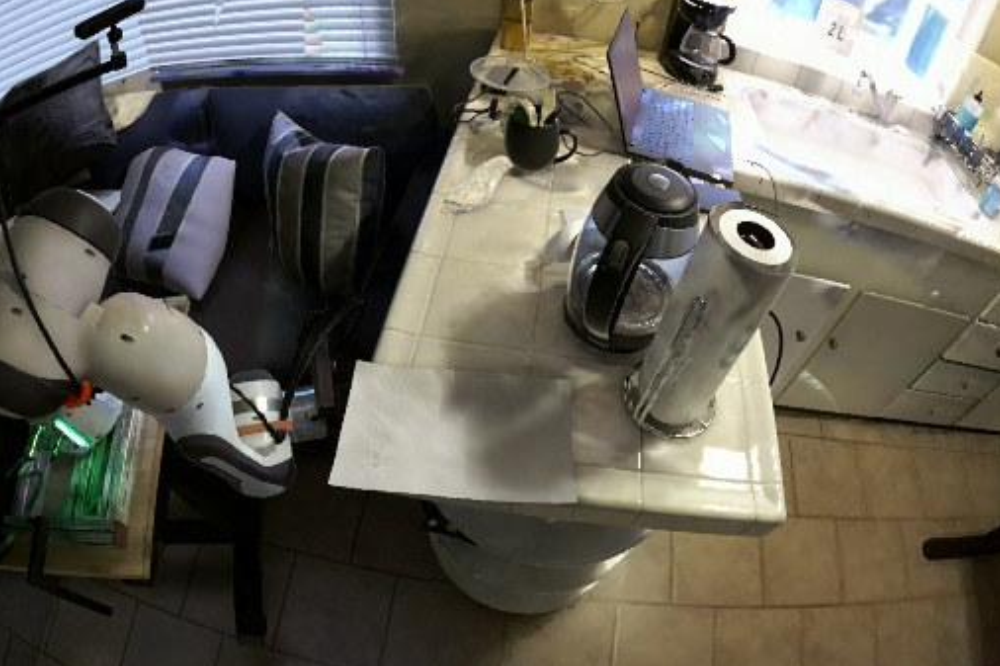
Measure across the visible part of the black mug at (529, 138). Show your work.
Actual size: about 13.1 cm
Endpoints: (503, 138), (577, 138)
Apparent size = 577 - 503 = 74 px
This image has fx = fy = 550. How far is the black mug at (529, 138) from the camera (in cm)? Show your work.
Depth = focal length * actual size / apparent size = 550 * 13.1 / 74 = 97.4 cm
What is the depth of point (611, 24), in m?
1.38
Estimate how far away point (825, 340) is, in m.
1.45
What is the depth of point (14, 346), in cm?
32.5
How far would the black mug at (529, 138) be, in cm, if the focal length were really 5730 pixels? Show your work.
Depth = focal length * actual size / apparent size = 5730 * 13.1 / 74 = 1014.4 cm
